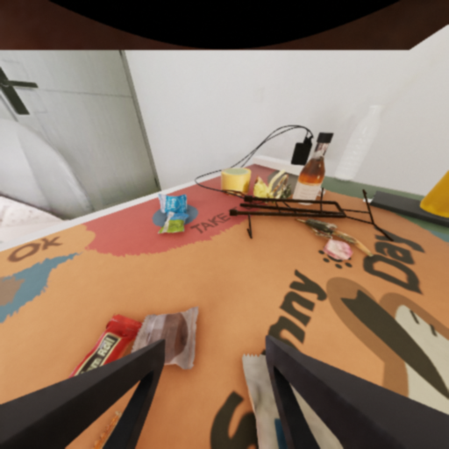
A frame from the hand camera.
lateral offset of the yellow tape roll from the gripper fingers?

4 cm to the right to line up with the yellow tape roll.

Where's the black wire rack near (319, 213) relative to you, gripper frame, all three ways?

Estimate: 20 cm to the right, 11 cm up and 20 cm forward.

How much up-down offset separates the glass bottle near (317, 171) from the TCP's approach line in the tool frame?

Nudge it 20 cm up.

Shift needed to aim at the blue snack packet near (180, 201), excluding any forward motion?

I'd say 9 cm to the left and 14 cm up.

how far to the point at (309, 167) from gripper tips in each direction

18 cm to the right, 21 cm up and 20 cm forward, relative to the hand.

